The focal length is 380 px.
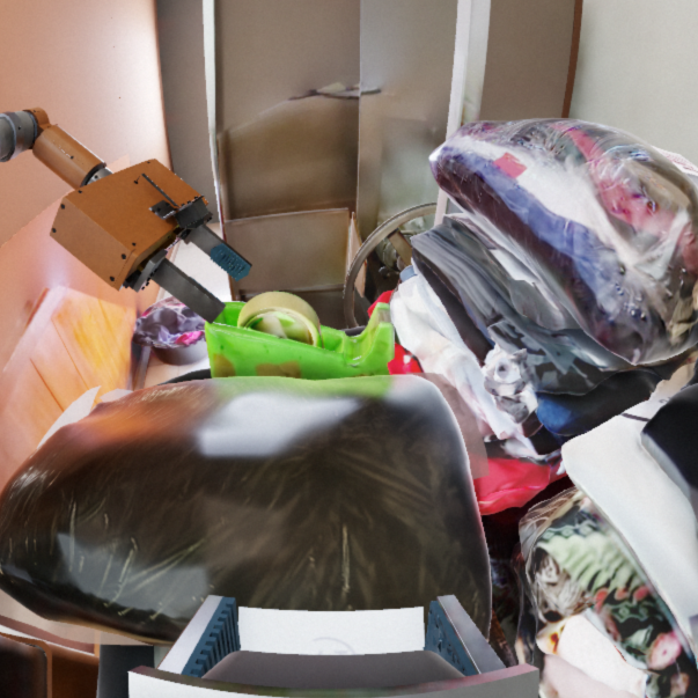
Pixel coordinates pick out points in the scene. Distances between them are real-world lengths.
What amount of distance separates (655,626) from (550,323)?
0.196m

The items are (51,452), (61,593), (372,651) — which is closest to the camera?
(372,651)

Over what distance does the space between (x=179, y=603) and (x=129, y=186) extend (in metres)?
0.338

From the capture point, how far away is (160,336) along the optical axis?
1.632m

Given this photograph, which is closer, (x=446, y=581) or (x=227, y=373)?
(x=446, y=581)

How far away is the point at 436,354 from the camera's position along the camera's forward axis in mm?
354

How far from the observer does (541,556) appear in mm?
158

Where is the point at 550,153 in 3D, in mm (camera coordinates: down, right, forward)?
(-132, 136, 204)

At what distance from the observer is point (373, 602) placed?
15.1cm

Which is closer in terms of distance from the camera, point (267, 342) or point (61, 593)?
point (61, 593)

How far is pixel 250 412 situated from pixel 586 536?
21.7cm

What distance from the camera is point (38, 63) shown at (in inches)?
25.21

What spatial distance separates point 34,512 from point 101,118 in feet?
5.980

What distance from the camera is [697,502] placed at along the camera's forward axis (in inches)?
4.16

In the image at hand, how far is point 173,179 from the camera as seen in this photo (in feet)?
1.147

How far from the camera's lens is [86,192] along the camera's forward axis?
24.2 cm

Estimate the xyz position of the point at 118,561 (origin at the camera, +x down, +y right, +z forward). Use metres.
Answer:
(0.107, -0.116, 0.143)
